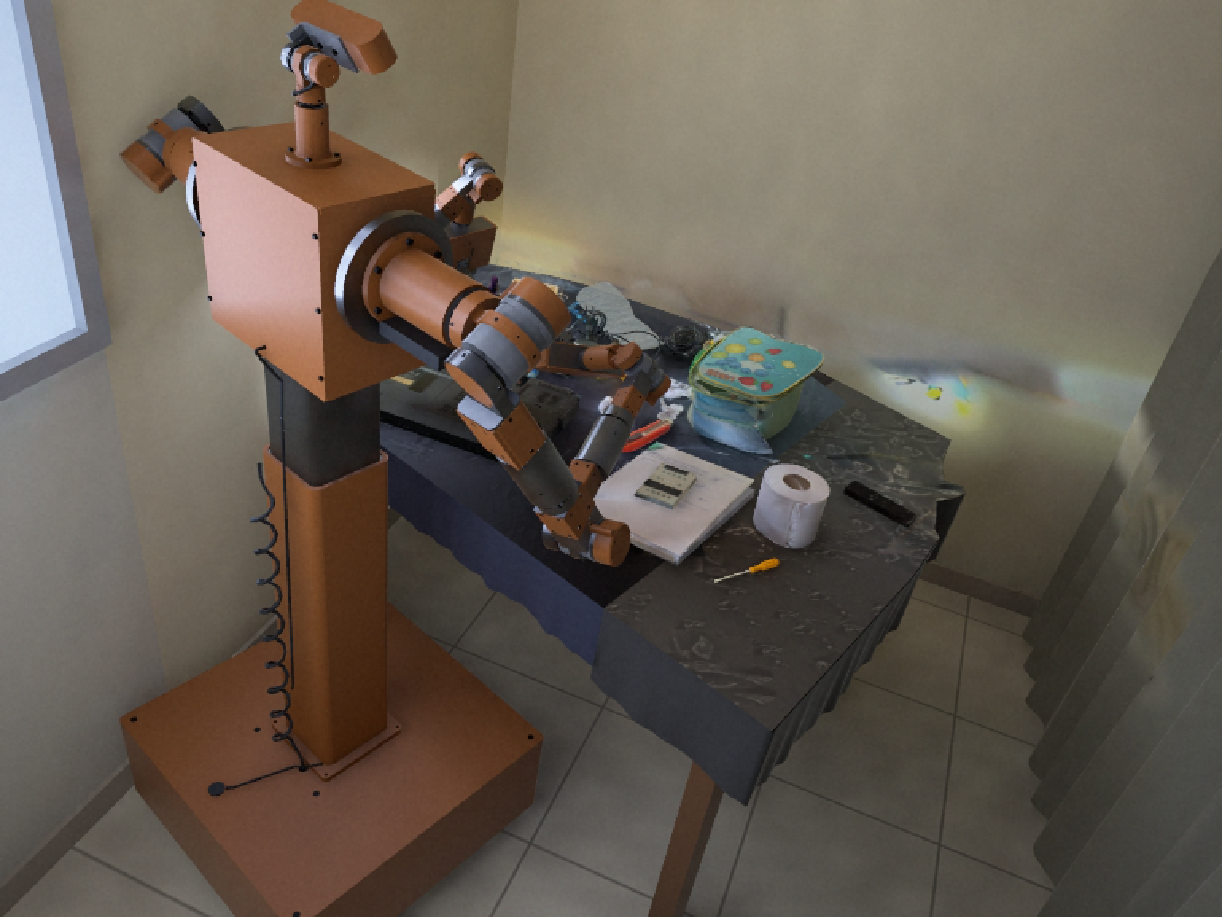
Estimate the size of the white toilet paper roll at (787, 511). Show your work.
Actual size ≈ 14.6 cm
Edges: (777, 544), (802, 466)
Size in pixels = √((802 - 777)² + (544 - 466)²) = 82 px
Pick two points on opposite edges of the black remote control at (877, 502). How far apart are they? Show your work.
Actual size ≈ 13.9 cm
Edges: (846, 485), (913, 522)
Size in pixels = √((913 - 846)² + (522 - 485)²) = 77 px
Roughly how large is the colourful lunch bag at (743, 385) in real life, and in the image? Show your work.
Actual size ≈ 23.0 cm
Edges: (690, 366), (797, 406)
Size in pixels = √((797 - 690)² + (406 - 366)²) = 114 px
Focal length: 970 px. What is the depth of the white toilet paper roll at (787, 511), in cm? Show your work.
Distance = focal length · actual size / size in pixels = 970 · 14.6 / 82 = 172.7 cm
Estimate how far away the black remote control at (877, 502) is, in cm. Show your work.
Distance = focal length · actual size / size in pixels = 970 · 13.9 / 77 = 175.1 cm
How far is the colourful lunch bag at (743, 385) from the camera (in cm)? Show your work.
Distance = focal length · actual size / size in pixels = 970 · 23.0 / 114 = 195.7 cm
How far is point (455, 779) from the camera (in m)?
1.772
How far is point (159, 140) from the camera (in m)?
1.398
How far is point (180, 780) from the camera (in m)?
1.693
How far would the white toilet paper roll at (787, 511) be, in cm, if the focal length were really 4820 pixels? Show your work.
Distance = focal length · actual size / size in pixels = 4820 · 14.6 / 82 = 858.2 cm
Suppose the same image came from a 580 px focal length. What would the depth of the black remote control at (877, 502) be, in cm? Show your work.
Distance = focal length · actual size / size in pixels = 580 · 13.9 / 77 = 104.7 cm
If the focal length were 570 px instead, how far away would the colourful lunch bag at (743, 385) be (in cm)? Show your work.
Distance = focal length · actual size / size in pixels = 570 · 23.0 / 114 = 115.0 cm
